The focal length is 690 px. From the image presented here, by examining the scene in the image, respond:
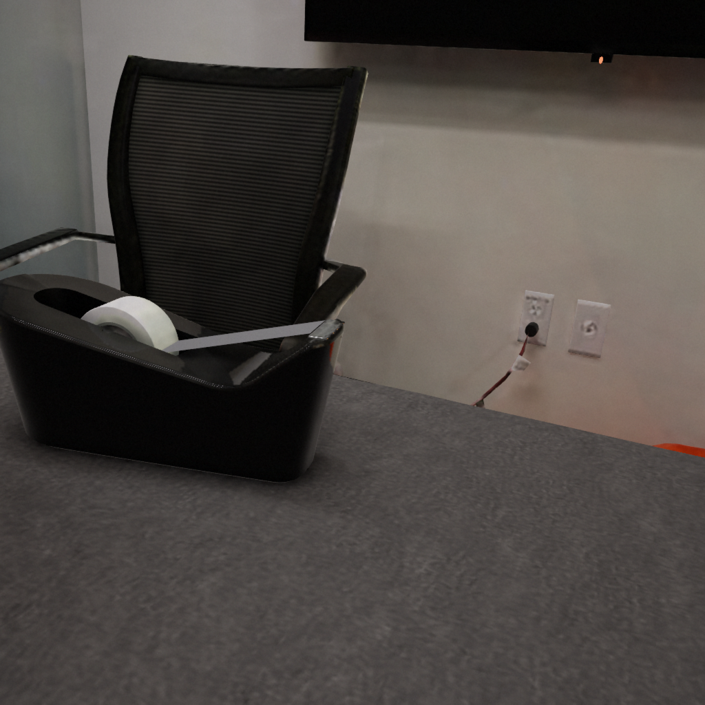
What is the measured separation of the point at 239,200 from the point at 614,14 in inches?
29.03

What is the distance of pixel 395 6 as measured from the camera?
4.484 feet

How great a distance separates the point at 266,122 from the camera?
3.802 feet

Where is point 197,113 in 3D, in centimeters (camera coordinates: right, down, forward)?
(-26.8, -41.3, 119.6)

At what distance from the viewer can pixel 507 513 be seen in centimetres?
28.3

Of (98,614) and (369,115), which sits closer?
(98,614)

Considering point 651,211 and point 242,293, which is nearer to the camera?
point 242,293

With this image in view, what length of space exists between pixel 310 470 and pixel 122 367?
91 millimetres

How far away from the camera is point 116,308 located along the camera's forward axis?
0.30m

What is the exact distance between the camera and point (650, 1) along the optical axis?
3.916 ft

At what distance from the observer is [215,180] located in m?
1.19

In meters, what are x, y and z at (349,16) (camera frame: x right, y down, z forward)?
(-0.006, -0.685, 1.409)

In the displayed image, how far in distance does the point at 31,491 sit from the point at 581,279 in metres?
1.38

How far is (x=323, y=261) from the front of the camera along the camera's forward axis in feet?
3.73

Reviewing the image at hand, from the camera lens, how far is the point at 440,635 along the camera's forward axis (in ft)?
0.71

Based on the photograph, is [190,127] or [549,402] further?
[549,402]

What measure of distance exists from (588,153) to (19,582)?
55.64 inches
